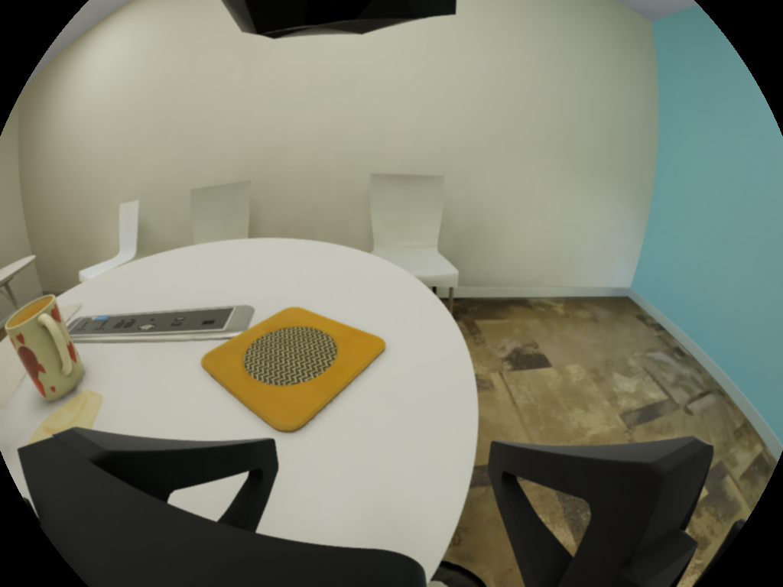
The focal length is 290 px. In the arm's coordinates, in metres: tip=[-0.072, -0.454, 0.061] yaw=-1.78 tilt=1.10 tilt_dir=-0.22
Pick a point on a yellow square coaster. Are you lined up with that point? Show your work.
Yellow square coaster: at (286, 376)
Where the gripper would land if lowered straight down: (382, 528)
Error right in the picture ~ -0.091 m
Error up in the picture ~ 0.132 m
Picture right, in the arm's axes = (cos(yaw), sin(yaw)) = (cos(-1.78), sin(-1.78)) = (-0.208, -0.978)
Picture up, in the arm's axes = (-sin(yaw), cos(yaw)) = (0.978, -0.208)
Move = error right * picture right + error up * picture up = -0.091 * (-0.208, -0.978) + 0.132 * (0.978, -0.208) = (0.148, 0.062) m
Target = tip + move = (-0.072, -0.454) + (0.148, 0.062) = (0.076, -0.392) m
Length of the move = sqrt(0.148**2 + 0.062**2) = 0.160 m
Lined up (within 0.02 m)? 0.160 >= 0.02, so no
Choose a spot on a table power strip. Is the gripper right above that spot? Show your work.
Table power strip: at (230, 320)
Where the gripper would land if lowered straight down: (382, 528)
Error right in the picture ~ -0.197 m
Error up in the picture ~ 0.221 m
Picture right, in the arm's axes = (cos(yaw), sin(yaw)) = (cos(-1.78), sin(-1.78)) = (-0.208, -0.978)
Picture up, in the arm's axes = (-sin(yaw), cos(yaw)) = (0.978, -0.208)
Move = error right * picture right + error up * picture up = -0.197 * (-0.208, -0.978) + 0.221 * (0.978, -0.208) = (0.257, 0.147) m
Target = tip + move = (-0.072, -0.454) + (0.257, 0.147) = (0.185, -0.307) m
Length of the move = sqrt(0.257**2 + 0.147**2) = 0.296 m
Lined up (within 0.02 m)? 0.296 >= 0.02, so no
